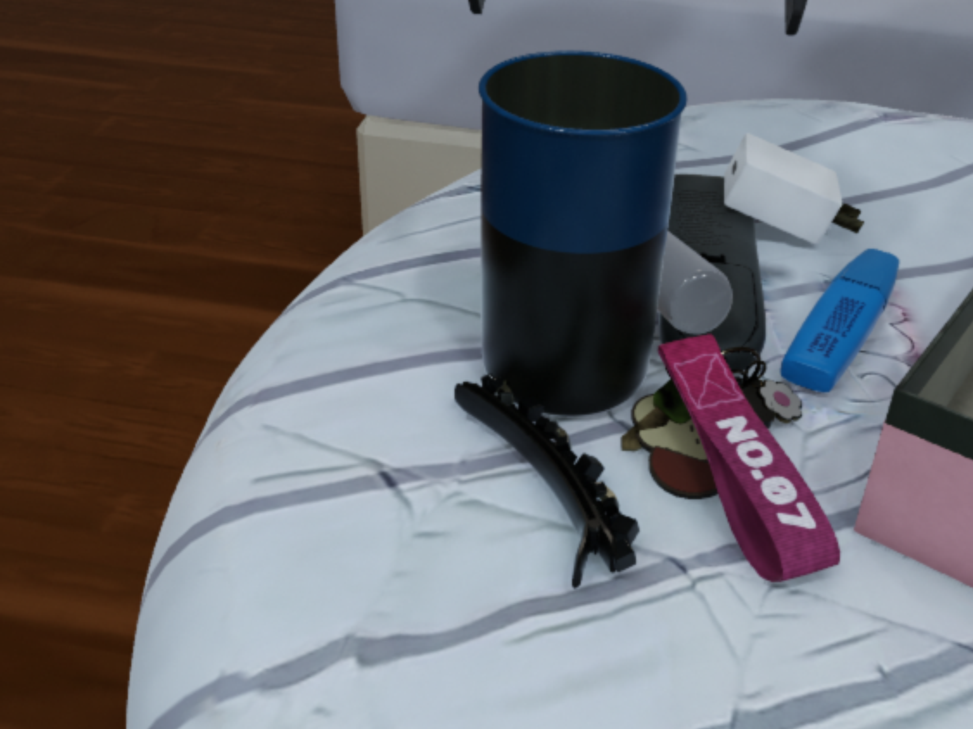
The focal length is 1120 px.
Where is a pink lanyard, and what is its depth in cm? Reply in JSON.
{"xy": [716, 453], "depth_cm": 37.1}
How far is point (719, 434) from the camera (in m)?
0.369
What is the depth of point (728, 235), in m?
0.492
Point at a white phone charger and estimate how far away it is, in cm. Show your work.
Pixel: (768, 197)
Endpoints: (729, 165), (862, 224)
Size in the image = sqrt((862 - 729)**2 + (224 - 165)**2) = 145 px
Actual size ~ 6.7 cm
Distance from the camera = focal length * actual size / size in the image = 1120 * 6.7 / 145 = 51.8 cm
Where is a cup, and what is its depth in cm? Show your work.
Pixel: (540, 270)
Endpoints: (583, 52), (583, 415)
Size in the image = 415 - 52 = 363 px
Actual size ~ 12.9 cm
Distance from the camera = focal length * actual size / size in the image = 1120 * 12.9 / 363 = 39.8 cm
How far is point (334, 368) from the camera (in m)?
0.425
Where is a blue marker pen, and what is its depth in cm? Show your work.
Pixel: (847, 310)
Endpoints: (805, 318), (858, 352)
Size in the image = sqrt((858 - 805)**2 + (352 - 318)**2) = 63 px
Actual size ~ 2.5 cm
Distance from the camera = focal length * actual size / size in the image = 1120 * 2.5 / 63 = 44.4 cm
